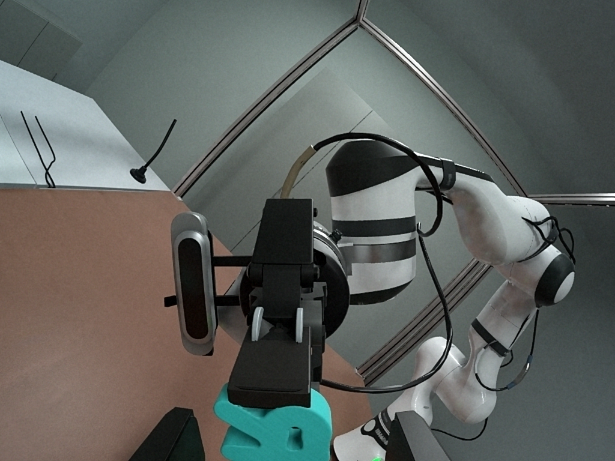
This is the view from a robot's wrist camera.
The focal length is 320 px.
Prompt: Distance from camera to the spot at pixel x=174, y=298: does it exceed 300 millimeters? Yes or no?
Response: No.

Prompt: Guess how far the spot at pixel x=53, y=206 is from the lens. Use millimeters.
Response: Roughly 541 millimeters from the viewpoint.

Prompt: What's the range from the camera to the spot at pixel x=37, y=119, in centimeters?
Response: Depth: 68.3 centimeters.

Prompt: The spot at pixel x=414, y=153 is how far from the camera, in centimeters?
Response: Roughly 20.9 centimeters from the viewpoint.

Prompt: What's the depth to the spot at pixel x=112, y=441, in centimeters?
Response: Its depth is about 29.7 centimeters.

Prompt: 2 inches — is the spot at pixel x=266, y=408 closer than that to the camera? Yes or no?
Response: No.

